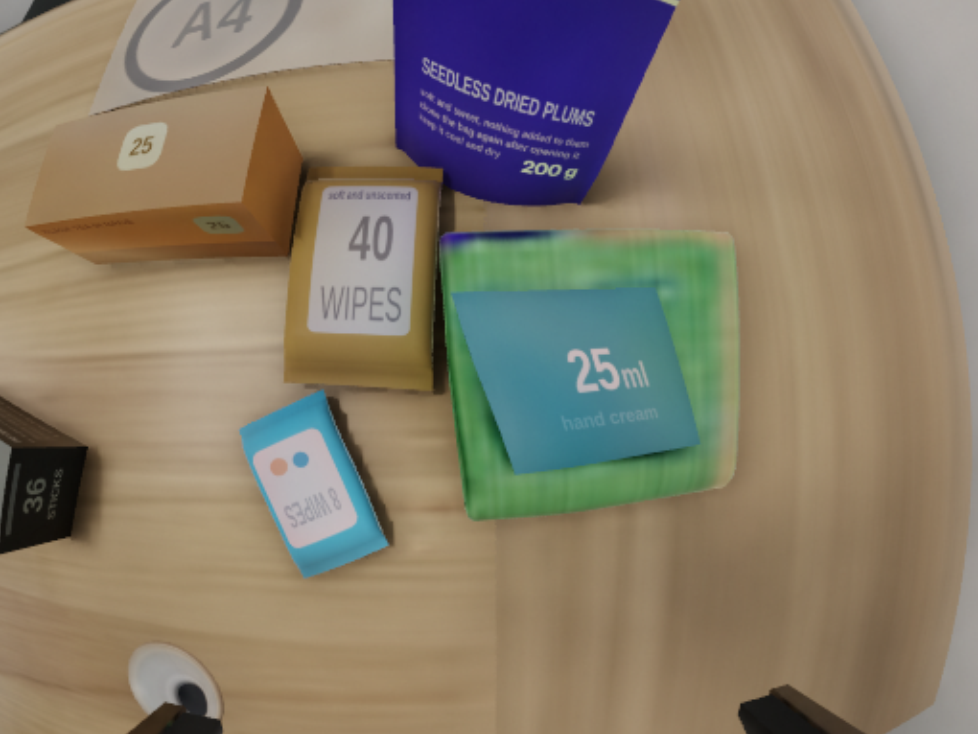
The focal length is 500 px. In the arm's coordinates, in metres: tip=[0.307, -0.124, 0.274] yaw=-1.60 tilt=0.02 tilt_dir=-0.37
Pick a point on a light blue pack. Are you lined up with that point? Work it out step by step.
Light blue pack: pixel (348, 529)
Going straight down, the gripper lands at: (455, 538)
Offset right in the picture: about -0.057 m
Offset up in the picture: about 0.008 m
Picture right, in the arm's axes = (cos(yaw), sin(yaw)) = (cos(-1.60), sin(-1.60)) = (-0.029, -1.000)
Picture up, in the arm's axes = (-sin(yaw), cos(yaw)) = (1.000, -0.029)
Move = offset right * picture right + offset up * picture up = -0.057 * (-0.029, -1.000) + 0.008 * (1.000, -0.029) = (0.010, 0.057) m
New position = tip + move = (0.307, -0.124) + (0.010, 0.057) = (0.317, -0.067) m
Length of the move = sqrt(0.010^2 + 0.057^2) = 0.058 m
Lined up (within 0.02 m)? 0.058 >= 0.02, so no
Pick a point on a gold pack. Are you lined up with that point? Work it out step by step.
Gold pack: pixel (365, 294)
Going straight down, the gripper lands at: (455, 538)
Offset right in the picture: about -0.047 m
Offset up in the picture: about 0.131 m
Picture right, in the arm's axes = (cos(yaw), sin(yaw)) = (cos(-1.60), sin(-1.60)) = (-0.029, -1.000)
Picture up, in the arm's axes = (-sin(yaw), cos(yaw)) = (1.000, -0.029)
Move = offset right * picture right + offset up * picture up = -0.047 * (-0.029, -1.000) + 0.131 * (1.000, -0.029) = (0.132, 0.043) m
New position = tip + move = (0.307, -0.124) + (0.132, 0.043) = (0.439, -0.081) m
Length of the move = sqrt(0.132^2 + 0.043^2) = 0.139 m
Lined up (within 0.02 m)? 0.139 >= 0.02, so no
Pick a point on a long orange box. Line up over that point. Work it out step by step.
Long orange box: pixel (208, 181)
Going straight down, the gripper lands at: (455, 538)
Offset right in the picture: about -0.121 m
Offset up in the picture: about 0.178 m
Picture right, in the arm's axes = (cos(yaw), sin(yaw)) = (cos(-1.60), sin(-1.60)) = (-0.029, -1.000)
Picture up, in the arm's axes = (-sin(yaw), cos(yaw)) = (1.000, -0.029)
Move = offset right * picture right + offset up * picture up = -0.121 * (-0.029, -1.000) + 0.178 * (1.000, -0.029) = (0.182, 0.116) m
New position = tip + move = (0.307, -0.124) + (0.182, 0.116) = (0.489, -0.008) m
Length of the move = sqrt(0.182^2 + 0.116^2) = 0.216 m
Lined up before the move (within 0.02 m)? 0.216 >= 0.02, so no
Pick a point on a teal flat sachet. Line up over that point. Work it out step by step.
Teal flat sachet: pixel (572, 344)
Going straight down, the gripper lands at: (455, 538)
Offset right in the picture: about 0.058 m
Offset up in the picture: about 0.105 m
Picture right, in the arm's axes = (cos(yaw), sin(yaw)) = (cos(-1.60), sin(-1.60)) = (-0.029, -1.000)
Picture up, in the arm's axes = (-sin(yaw), cos(yaw)) = (1.000, -0.029)
Move = offset right * picture right + offset up * picture up = 0.058 * (-0.029, -1.000) + 0.105 * (1.000, -0.029) = (0.103, -0.061) m
New position = tip + move = (0.307, -0.124) + (0.103, -0.061) = (0.410, -0.185) m
Length of the move = sqrt(0.103^2 + (-0.061)^2) = 0.120 m
Lined up before the move (within 0.02 m)? 0.120 >= 0.02, so no
